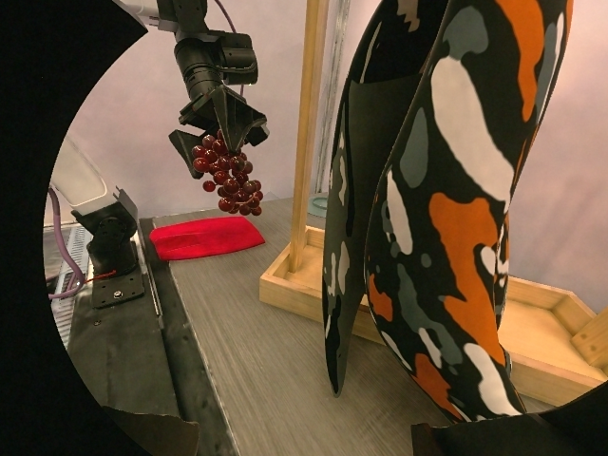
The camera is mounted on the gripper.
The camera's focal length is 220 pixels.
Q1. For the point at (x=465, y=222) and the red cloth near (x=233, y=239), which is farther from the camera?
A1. The red cloth near (x=233, y=239).

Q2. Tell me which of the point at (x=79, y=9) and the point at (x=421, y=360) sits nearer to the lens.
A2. The point at (x=79, y=9).

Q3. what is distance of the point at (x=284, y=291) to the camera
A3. 15.0 in.

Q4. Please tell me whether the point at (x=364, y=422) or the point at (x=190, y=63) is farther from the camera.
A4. The point at (x=190, y=63).

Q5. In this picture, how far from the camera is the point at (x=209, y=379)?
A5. 11.8 in.

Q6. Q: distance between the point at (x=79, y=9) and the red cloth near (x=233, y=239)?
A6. 23.3 in.

